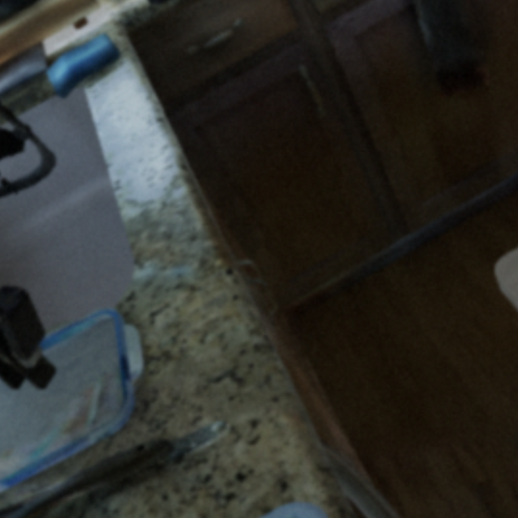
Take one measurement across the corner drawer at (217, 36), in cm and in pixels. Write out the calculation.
Physical span ≈ 13.4 cm
Edge pixels: (197, 0), (232, 63)
Apparent span = sqrt((232 - 197)^2 + (63 - 0)^2) = 72 px
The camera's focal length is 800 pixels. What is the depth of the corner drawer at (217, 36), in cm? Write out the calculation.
Distance from the camera = focal length * physical span / apparent span = 800 * 13.4 / 72 = 148.9 cm
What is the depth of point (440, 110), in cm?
185.1
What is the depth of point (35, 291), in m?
1.382
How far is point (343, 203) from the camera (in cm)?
190.6
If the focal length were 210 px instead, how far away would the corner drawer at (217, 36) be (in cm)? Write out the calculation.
Distance from the camera = focal length * physical span / apparent span = 210 * 13.4 / 72 = 39.1 cm
